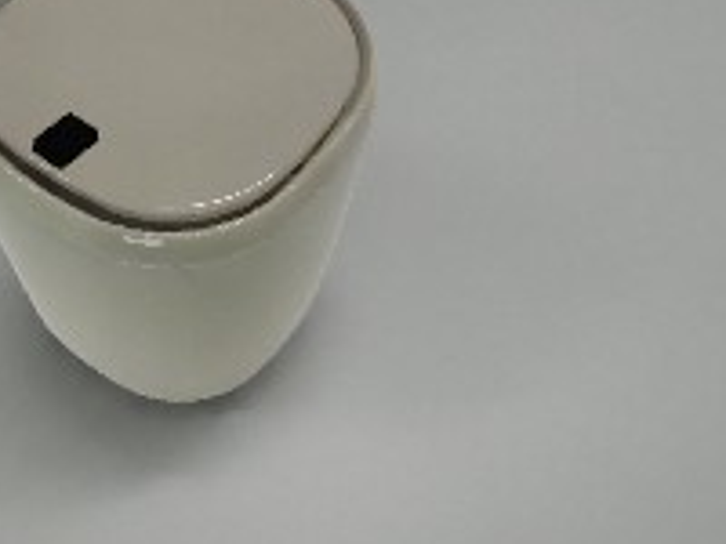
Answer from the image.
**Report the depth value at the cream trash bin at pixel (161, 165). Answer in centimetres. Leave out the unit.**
21.8

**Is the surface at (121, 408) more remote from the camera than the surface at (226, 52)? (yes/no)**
yes

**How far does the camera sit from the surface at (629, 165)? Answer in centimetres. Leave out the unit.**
44.6

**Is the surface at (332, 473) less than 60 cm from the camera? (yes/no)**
yes

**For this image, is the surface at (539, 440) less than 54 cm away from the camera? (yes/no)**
yes

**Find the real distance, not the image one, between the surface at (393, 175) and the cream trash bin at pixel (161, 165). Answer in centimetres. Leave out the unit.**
21.1

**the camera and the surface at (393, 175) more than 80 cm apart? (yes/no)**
no

